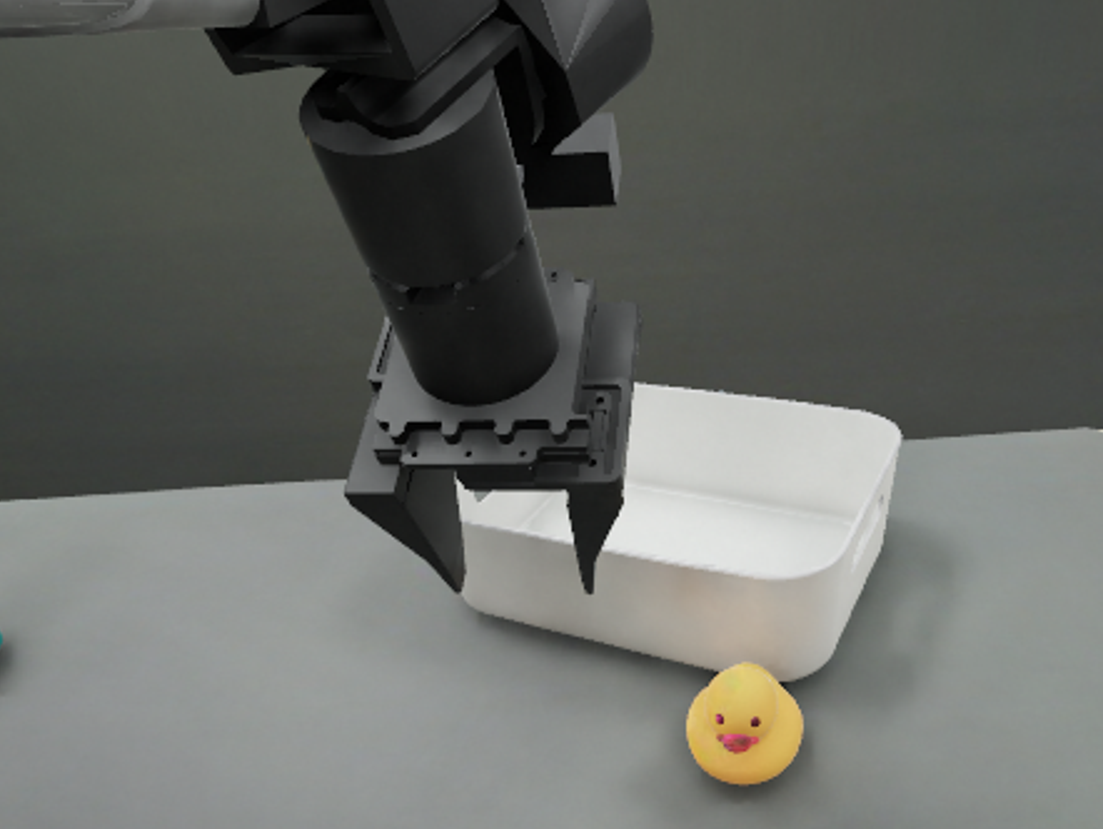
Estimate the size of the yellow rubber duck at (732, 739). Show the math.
Real size: about 6.4 cm
Edge pixels: (703, 769), (783, 689)
Size in pixels = sqrt((783 - 703)^2 + (769 - 689)^2) = 113 px
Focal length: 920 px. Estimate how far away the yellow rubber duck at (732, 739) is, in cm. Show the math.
Depth = focal length * real size / size in pixels = 920 * 6.4 / 113 = 52.1 cm
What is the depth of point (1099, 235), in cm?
129.7
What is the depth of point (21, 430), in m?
1.62
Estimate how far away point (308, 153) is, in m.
1.31
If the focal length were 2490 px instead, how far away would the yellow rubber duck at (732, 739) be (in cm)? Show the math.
Depth = focal length * real size / size in pixels = 2490 * 6.4 / 113 = 141.0 cm
